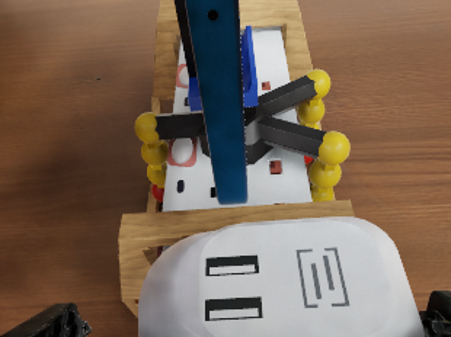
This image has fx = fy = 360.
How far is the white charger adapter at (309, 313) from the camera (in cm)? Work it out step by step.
Physical span: about 6.7 cm
Edge pixels: (138, 320), (417, 310)
Span in pixels = sqrt((417 - 138)^2 + (320 - 310)^2) = 279 px
Distance = focal length * physical span / span in pixels = 360 * 6.7 / 279 = 8.6 cm
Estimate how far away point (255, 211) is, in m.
0.122
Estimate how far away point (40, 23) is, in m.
0.366
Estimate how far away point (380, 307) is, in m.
0.080
